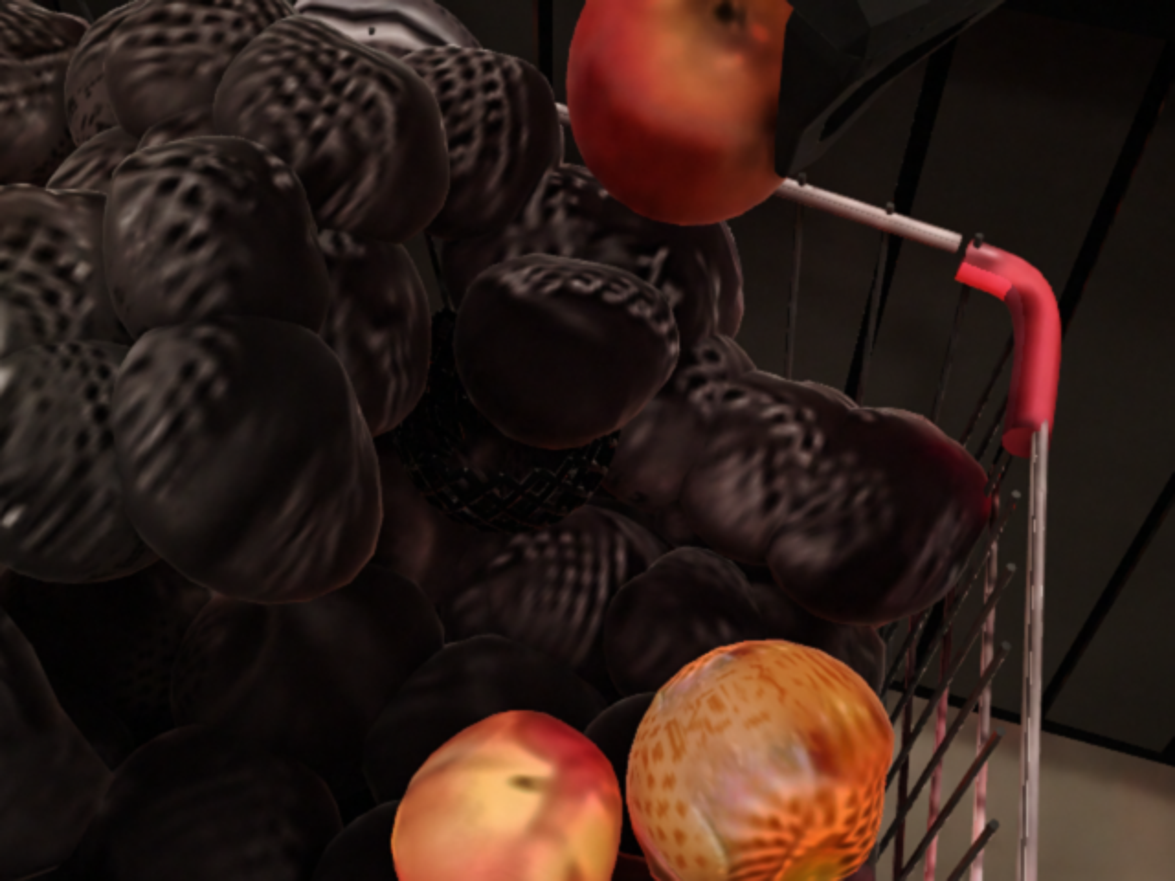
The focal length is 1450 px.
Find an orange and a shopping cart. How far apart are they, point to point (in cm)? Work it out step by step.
Orange: pixel (766, 782), depth ≈ 44.5 cm
Shopping cart: pixel (1021, 399), depth ≈ 54.0 cm
Offset in the image plane ≈ 16.1 cm
Depth offset = 54.0 - 44.5 = 9.5 cm
Straight-line distance = √(offset in the image plane² + depth offset²) = √(16.1² + 9.5²) = 18.7 cm
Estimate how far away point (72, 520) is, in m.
0.469
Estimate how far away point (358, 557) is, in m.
0.500
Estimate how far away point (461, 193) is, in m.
0.558
